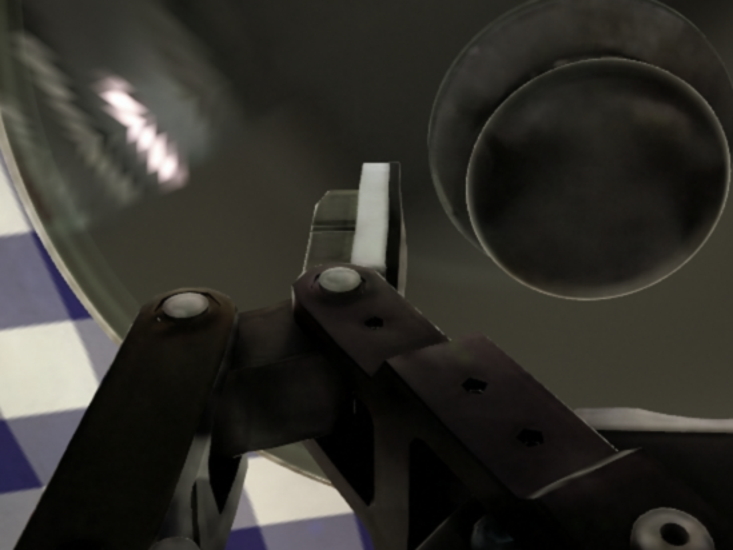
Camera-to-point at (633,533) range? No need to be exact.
About 7 cm from the camera.
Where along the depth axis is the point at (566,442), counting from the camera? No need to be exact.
Close to 9 cm.
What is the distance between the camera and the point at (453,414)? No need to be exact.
It's about 9 cm away.
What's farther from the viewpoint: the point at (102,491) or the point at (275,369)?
The point at (275,369), by depth.
